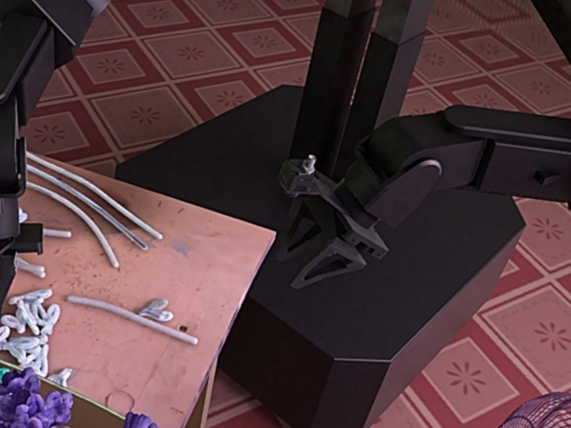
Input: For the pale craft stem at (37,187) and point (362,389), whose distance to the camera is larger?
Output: point (362,389)
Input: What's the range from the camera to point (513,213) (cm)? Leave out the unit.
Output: 146.1
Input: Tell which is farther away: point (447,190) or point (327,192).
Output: point (447,190)
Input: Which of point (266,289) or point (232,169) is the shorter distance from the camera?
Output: point (266,289)
